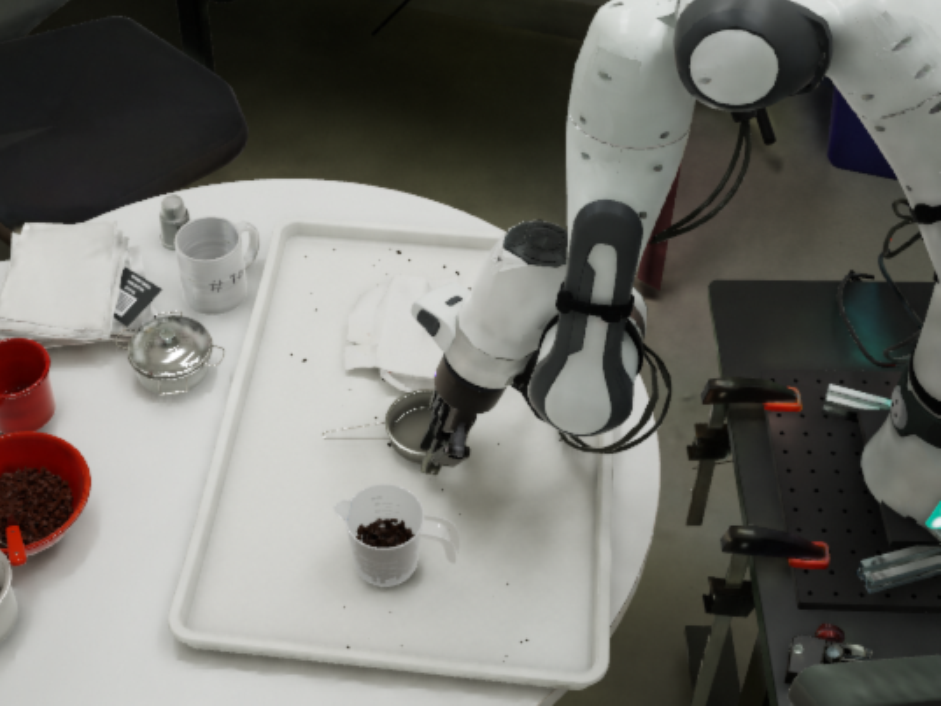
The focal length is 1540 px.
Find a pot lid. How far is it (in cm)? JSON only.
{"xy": [158, 351], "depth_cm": 181.3}
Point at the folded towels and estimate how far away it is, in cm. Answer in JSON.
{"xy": [72, 265], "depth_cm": 189.0}
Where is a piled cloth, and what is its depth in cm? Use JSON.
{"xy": [18, 328], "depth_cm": 183.7}
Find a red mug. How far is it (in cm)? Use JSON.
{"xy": [6, 389], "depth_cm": 184.0}
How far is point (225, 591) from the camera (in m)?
1.634
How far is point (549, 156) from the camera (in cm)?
322.5
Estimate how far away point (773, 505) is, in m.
1.609
